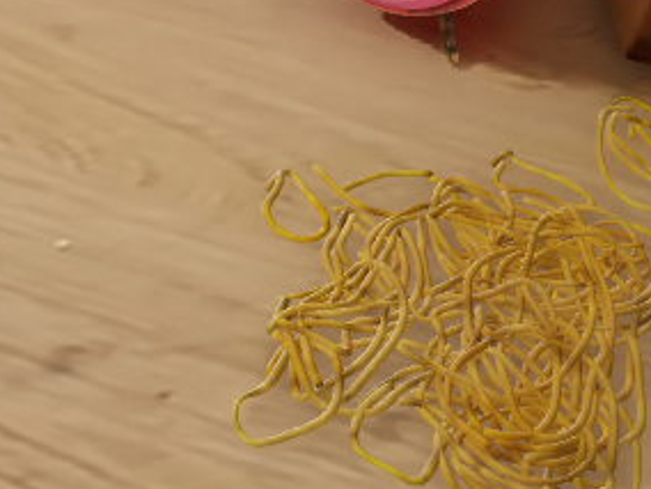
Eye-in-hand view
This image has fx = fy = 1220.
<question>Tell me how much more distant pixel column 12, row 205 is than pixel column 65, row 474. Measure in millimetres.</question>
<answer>About 49 millimetres.</answer>
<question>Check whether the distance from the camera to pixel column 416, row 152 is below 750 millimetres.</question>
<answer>Yep.</answer>
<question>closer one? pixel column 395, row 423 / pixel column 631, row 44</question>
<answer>Pixel column 395, row 423.</answer>
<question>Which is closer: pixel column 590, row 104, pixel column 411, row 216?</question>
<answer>Pixel column 411, row 216.</answer>
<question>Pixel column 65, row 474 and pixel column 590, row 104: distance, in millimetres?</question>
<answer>About 198 millimetres.</answer>
